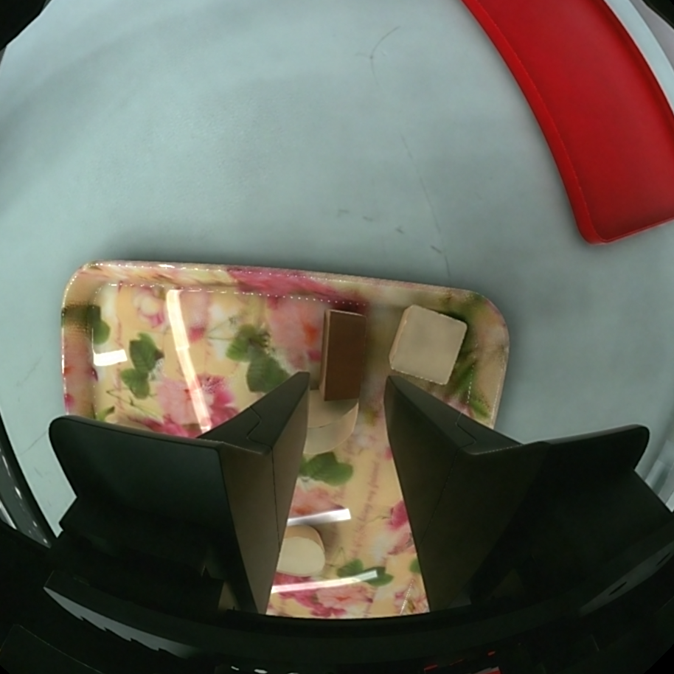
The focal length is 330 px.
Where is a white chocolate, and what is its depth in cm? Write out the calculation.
Location: (438, 336)
Endpoints: (416, 376), (438, 312)
Span in pixels = sqrt((438 - 416)**2 + (376 - 312)**2) = 68 px
Actual span ~ 2.7 cm
Depth = focal length * actual span / span in pixels = 330 * 2.7 / 68 = 13.1 cm
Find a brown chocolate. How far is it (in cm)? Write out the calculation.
Location: (347, 368)
Endpoints: (339, 400), (345, 312)
Span in pixels = sqrt((345 - 339)**2 + (400 - 312)**2) = 88 px
Actual span ~ 3.4 cm
Depth = focal length * actual span / span in pixels = 330 * 3.4 / 88 = 12.8 cm
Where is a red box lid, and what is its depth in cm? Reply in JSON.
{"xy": [618, 173], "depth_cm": 13.9}
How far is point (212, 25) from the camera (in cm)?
12.9
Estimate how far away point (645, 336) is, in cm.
15.0
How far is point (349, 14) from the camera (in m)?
0.130
